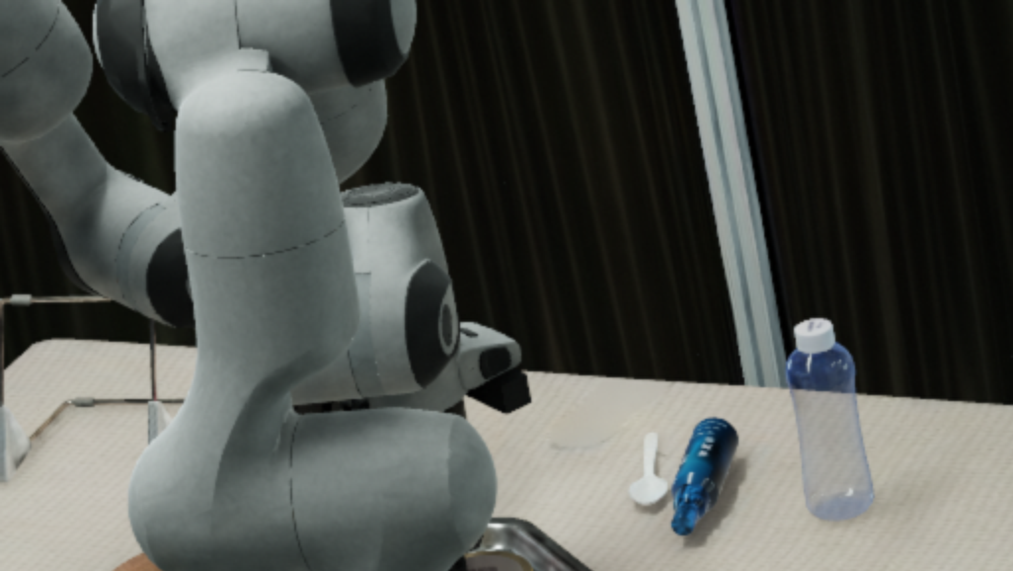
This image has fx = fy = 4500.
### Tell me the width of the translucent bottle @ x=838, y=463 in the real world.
approximately 0.05 m

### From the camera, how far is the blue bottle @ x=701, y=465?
approximately 3.71 m

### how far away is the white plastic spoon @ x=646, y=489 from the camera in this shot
approximately 3.77 m

